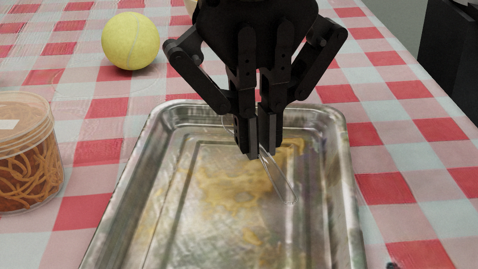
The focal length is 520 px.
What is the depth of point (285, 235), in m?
0.38
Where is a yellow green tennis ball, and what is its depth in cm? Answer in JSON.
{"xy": [136, 39], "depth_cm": 57.5}
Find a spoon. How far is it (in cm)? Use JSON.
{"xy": [282, 191], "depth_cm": 35.2}
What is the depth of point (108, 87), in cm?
58.1
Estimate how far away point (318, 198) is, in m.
0.41
